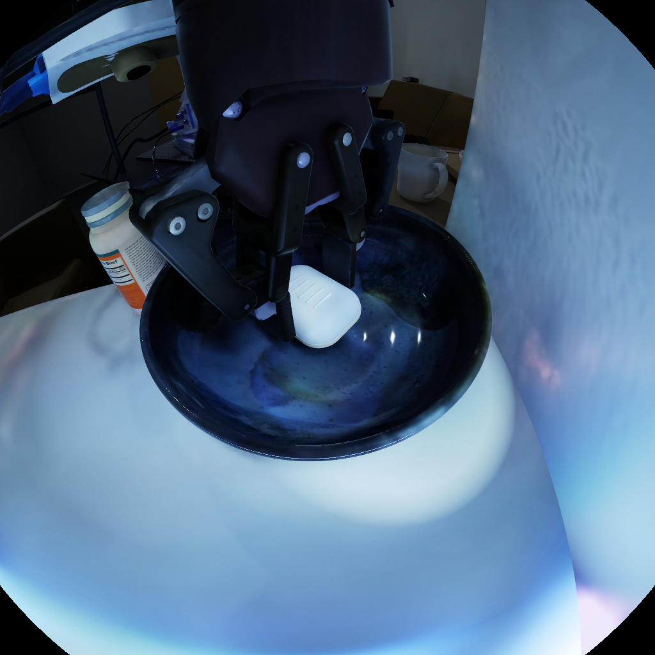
Does the white cup at (412, 178) appear deeper in the image than the surface at (198, 205)?
(A) No (B) Yes

(B)

Does the surface at (480, 279) appear deeper in the image than the surface at (225, 329)?
(A) Yes (B) No

(B)

Does the surface at (354, 93) appear deeper in the image than the surface at (379, 416)?
(A) Yes (B) No

(B)

